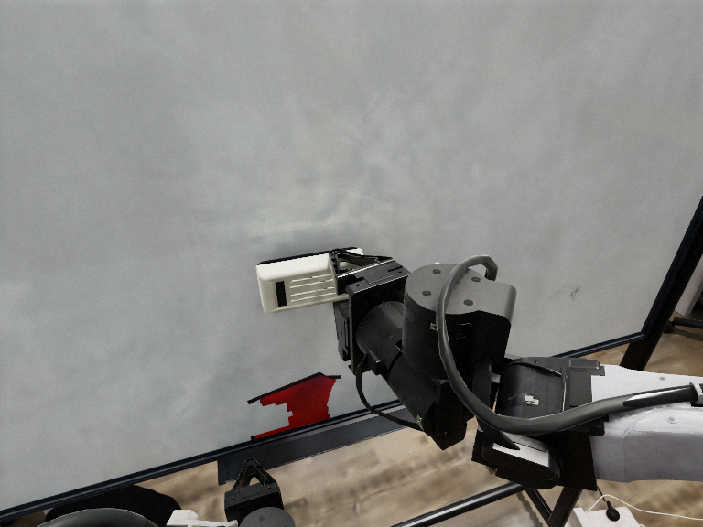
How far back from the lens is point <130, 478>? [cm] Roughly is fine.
59

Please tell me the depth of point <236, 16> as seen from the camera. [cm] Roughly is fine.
35

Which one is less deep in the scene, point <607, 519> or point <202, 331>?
point <202, 331>

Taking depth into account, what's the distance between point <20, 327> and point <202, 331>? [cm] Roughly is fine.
17

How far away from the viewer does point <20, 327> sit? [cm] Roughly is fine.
43

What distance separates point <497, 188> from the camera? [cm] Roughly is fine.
52

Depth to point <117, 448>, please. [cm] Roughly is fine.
55

